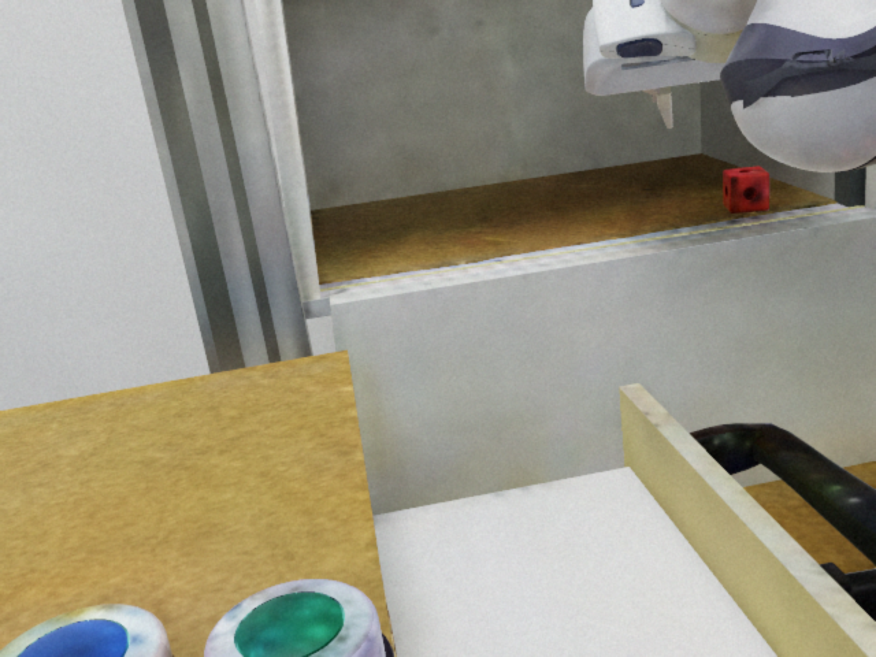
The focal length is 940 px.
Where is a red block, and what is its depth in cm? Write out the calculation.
Location: (748, 196)
Edges: (722, 189), (768, 189)
Size in pixels = 768 - 722 = 46 px
True size ≈ 4.2 cm
Depth = focal length * true size / size in pixels = 940 * 4.2 / 46 = 85.8 cm
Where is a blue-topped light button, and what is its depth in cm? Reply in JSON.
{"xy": [144, 637], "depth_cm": 35.6}
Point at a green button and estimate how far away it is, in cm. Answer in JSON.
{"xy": [288, 628], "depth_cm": 34.9}
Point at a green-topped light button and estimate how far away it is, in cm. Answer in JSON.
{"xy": [375, 643], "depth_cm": 34.9}
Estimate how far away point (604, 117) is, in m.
1.093
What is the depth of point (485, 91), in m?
1.063
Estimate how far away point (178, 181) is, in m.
0.682
